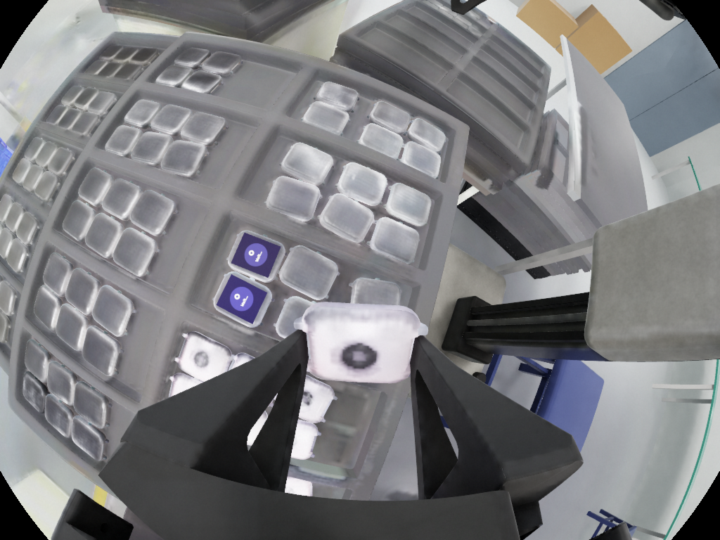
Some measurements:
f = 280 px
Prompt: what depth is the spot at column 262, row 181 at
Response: 253mm

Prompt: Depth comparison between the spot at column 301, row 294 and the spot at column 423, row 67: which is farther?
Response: the spot at column 423, row 67

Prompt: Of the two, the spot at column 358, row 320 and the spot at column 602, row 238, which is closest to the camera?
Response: the spot at column 358, row 320

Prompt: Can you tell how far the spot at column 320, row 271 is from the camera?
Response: 240mm

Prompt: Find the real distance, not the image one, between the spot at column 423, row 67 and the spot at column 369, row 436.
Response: 593mm

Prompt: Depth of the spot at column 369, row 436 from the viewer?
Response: 224mm

